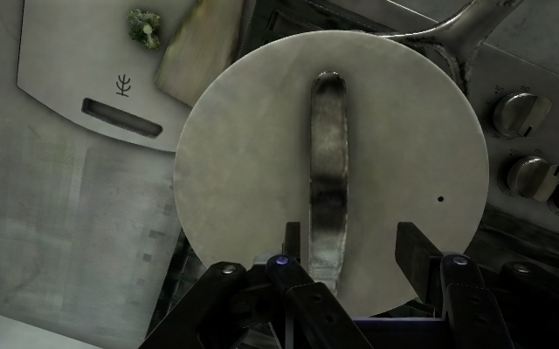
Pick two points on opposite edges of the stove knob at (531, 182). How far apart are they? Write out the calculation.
True size ~ 4.2 cm
Endpoints: (526, 197), (540, 157)
Apparent size = sqrt((540 - 526)**2 + (197 - 157)**2) = 42 px
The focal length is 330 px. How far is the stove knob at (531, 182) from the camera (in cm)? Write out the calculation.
Depth = focal length * true size / apparent size = 330 * 4.2 / 42 = 33.0 cm
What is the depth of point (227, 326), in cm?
11.7
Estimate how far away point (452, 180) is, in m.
0.205
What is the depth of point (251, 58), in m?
0.190
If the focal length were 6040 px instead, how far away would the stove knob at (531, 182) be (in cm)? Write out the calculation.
Depth = focal length * true size / apparent size = 6040 * 4.2 / 42 = 604.0 cm
